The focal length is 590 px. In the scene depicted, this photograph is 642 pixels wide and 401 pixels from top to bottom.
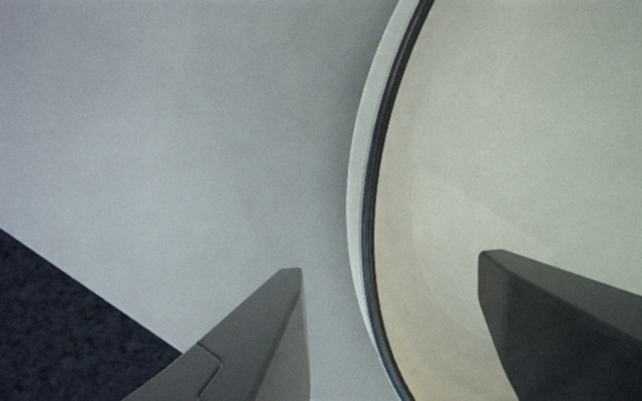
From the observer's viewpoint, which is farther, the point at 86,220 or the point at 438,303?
the point at 438,303

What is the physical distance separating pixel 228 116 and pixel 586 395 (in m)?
0.093

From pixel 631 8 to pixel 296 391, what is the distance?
147 millimetres

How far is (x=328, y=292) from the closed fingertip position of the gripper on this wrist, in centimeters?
5.3

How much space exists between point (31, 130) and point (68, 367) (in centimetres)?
90.2

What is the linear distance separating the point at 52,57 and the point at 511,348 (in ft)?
0.333

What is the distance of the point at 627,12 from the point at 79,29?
14.4 cm

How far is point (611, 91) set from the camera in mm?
172

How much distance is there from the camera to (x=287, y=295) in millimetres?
89

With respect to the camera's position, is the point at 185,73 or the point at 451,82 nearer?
the point at 185,73

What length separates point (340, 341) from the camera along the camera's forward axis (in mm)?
166

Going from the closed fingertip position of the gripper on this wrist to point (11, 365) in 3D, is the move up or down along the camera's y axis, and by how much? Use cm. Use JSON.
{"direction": "down", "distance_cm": 23.0}

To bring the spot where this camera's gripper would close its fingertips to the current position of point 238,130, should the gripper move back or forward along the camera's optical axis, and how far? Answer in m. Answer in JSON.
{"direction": "forward", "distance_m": 0.028}

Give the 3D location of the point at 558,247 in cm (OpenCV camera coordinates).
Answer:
(7.3, 1.4, 18.1)

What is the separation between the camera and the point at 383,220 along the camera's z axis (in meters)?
0.149

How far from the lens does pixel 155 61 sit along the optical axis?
12.5cm

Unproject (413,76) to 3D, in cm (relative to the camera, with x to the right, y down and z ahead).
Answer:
(2.2, -3.0, 14.2)

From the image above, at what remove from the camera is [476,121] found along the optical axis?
0.510 feet

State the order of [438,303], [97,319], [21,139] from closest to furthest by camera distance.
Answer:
1. [21,139]
2. [438,303]
3. [97,319]

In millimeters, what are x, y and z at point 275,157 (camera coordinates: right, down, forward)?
(-11, -10, 143)

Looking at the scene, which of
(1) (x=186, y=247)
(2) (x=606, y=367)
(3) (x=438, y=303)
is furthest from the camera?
(3) (x=438, y=303)

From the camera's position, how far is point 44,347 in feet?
2.914

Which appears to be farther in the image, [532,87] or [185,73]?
[532,87]

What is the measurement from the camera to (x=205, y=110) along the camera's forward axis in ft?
0.435

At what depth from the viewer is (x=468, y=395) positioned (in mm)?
171

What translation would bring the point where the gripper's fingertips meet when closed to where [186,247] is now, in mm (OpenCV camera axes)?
(-45, -5, 31)

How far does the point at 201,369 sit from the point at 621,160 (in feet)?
0.526
